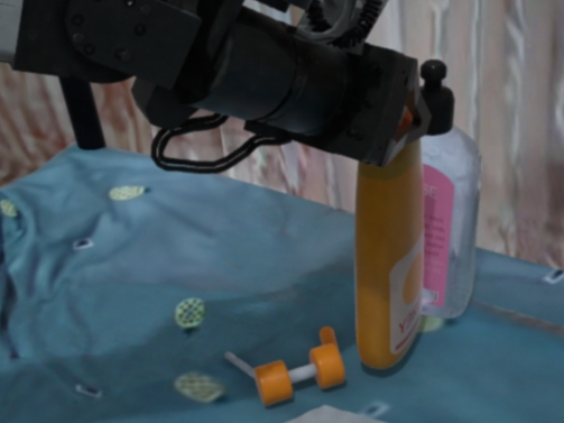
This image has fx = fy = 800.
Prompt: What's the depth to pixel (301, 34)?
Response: Depth: 403 mm.

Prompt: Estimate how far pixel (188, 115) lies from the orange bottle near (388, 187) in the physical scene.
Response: Looks like 183 mm.

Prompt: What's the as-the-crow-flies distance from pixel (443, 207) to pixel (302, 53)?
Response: roughly 242 mm

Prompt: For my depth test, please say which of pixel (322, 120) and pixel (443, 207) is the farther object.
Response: Pixel (443, 207).

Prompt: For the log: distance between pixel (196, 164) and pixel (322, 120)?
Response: About 77 mm.

